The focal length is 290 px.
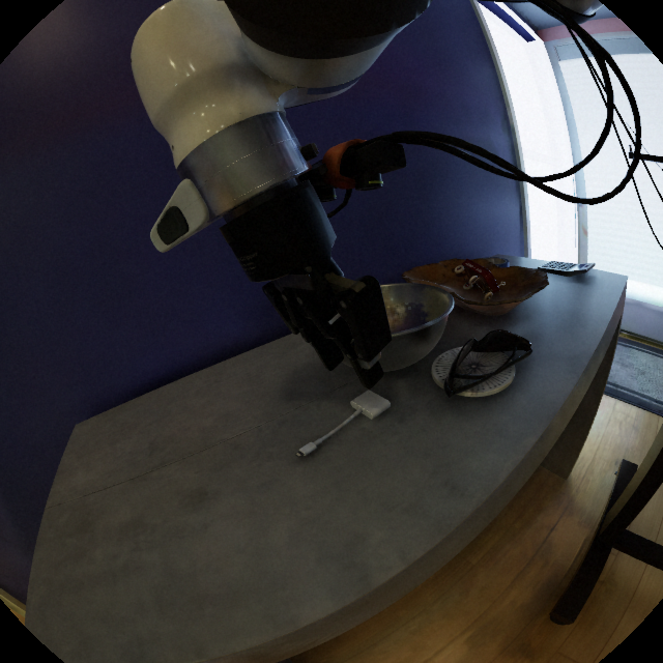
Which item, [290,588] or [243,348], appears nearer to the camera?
[290,588]

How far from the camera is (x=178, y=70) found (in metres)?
0.108

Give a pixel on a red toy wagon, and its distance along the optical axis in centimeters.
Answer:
[490,286], 47.3 centimeters

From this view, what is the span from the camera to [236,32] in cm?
11.5

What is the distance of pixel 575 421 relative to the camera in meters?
0.684

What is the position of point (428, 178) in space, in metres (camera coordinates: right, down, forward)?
(0.245, -0.387, 0.646)

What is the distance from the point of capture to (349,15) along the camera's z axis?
66 millimetres

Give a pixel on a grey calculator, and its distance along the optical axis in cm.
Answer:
(580, 268), 50.6 cm

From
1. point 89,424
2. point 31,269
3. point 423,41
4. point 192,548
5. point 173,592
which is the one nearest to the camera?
point 173,592

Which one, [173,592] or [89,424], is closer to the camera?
[173,592]

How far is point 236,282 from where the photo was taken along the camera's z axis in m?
0.484

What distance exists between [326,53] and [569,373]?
380mm

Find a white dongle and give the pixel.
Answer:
(371, 405)

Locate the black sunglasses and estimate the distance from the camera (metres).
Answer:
(497, 336), 0.315 metres

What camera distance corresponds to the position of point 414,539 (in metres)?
0.163

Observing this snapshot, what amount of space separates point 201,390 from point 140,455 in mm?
149

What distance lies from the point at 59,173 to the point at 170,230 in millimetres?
368

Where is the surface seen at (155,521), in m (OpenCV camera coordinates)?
(-0.165, 0.178, 0.200)

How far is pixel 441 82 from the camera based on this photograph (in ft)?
1.932

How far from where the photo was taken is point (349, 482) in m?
0.225

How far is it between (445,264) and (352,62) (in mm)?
576
